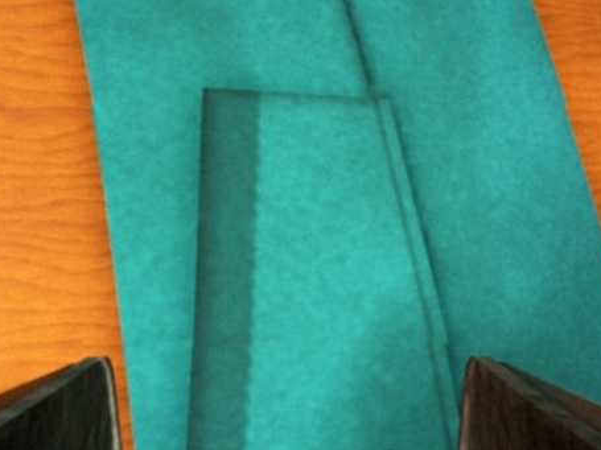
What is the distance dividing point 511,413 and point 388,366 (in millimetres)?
134

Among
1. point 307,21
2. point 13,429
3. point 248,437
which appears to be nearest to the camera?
point 13,429

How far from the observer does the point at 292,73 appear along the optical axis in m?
0.21

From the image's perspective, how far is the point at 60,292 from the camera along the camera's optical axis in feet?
0.61

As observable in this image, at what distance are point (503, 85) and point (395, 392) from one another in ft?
0.40

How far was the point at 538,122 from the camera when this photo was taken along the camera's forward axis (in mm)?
252

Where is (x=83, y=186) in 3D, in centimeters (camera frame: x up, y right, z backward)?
(1.1, -6.1, -19.6)

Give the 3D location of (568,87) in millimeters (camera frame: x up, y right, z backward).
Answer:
(54, 105, -275)

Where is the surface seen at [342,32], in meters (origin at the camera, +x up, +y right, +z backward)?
(0.062, 0.014, -0.224)

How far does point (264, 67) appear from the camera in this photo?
0.21m

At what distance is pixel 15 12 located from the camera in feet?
0.67

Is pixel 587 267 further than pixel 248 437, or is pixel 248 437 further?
pixel 587 267

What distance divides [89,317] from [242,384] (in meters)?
0.05

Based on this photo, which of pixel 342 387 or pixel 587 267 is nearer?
pixel 342 387

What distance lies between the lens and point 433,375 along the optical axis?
0.20 m

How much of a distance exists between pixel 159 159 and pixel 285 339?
2.39 inches

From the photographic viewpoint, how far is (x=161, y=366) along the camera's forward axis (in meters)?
0.18

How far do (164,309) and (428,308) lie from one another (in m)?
0.07

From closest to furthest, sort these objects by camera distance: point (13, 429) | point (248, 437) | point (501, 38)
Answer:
point (13, 429) → point (248, 437) → point (501, 38)

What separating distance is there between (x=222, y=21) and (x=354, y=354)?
0.11 m

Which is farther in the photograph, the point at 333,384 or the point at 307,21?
the point at 307,21

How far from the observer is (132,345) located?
179 millimetres

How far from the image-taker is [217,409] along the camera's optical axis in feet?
0.57
